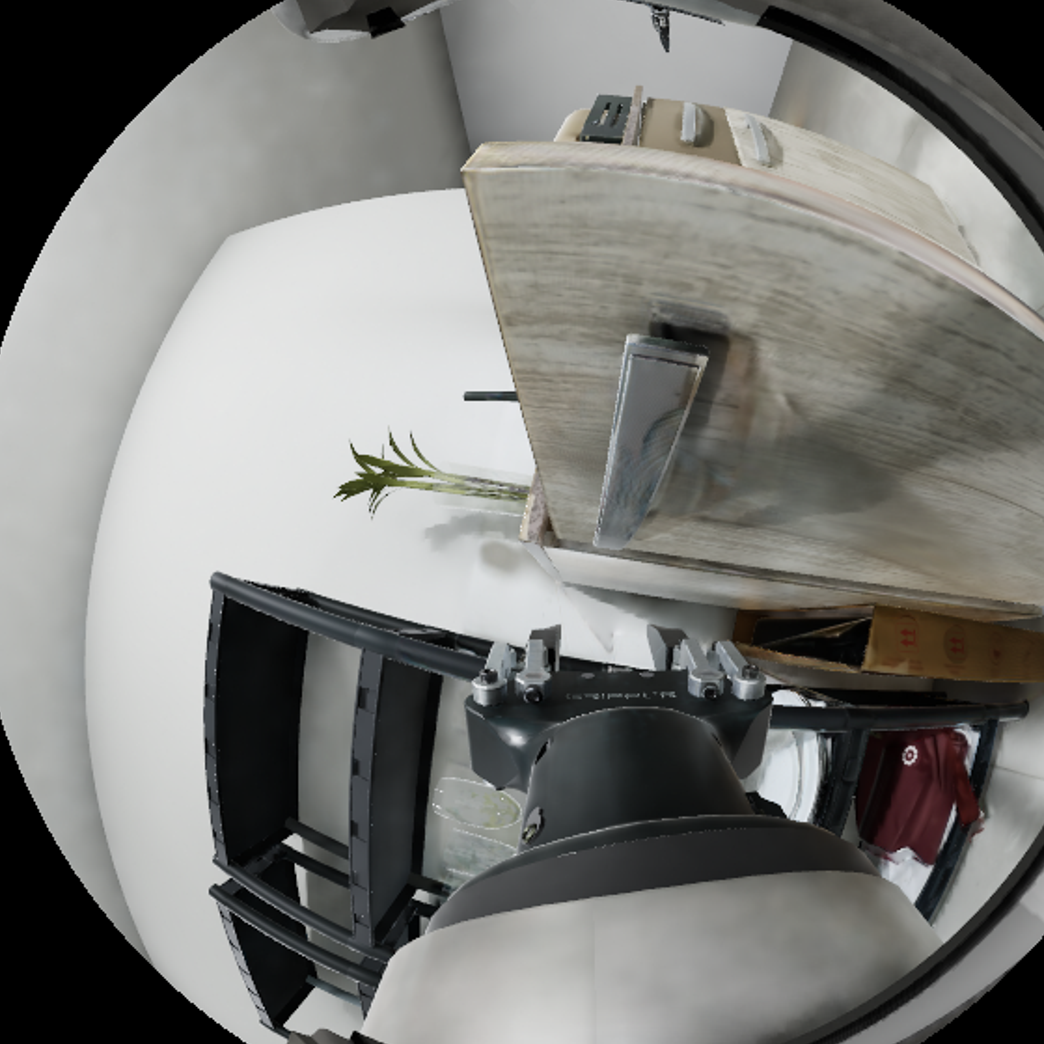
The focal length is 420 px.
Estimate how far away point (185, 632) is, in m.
0.749
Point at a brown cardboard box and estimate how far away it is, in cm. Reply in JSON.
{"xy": [918, 634], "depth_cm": 38.3}
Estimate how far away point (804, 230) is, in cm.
6.5
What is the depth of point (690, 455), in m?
0.183
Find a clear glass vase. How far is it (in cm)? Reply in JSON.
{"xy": [448, 480], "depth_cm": 65.3}
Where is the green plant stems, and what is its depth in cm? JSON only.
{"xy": [390, 467], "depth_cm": 63.6}
